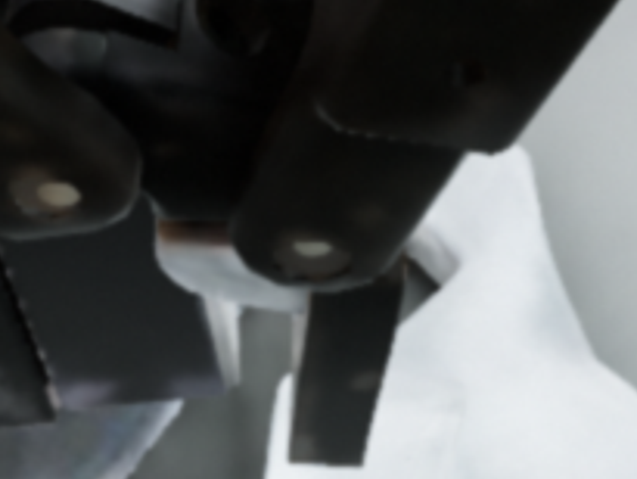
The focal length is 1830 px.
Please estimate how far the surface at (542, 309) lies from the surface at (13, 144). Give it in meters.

0.152 m.

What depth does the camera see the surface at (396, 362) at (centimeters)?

25.5 cm.

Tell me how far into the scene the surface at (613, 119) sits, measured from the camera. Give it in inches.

11.7 in.

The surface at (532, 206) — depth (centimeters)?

26.7 cm.

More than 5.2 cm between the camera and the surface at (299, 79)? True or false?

True.

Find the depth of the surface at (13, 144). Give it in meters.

0.114 m.

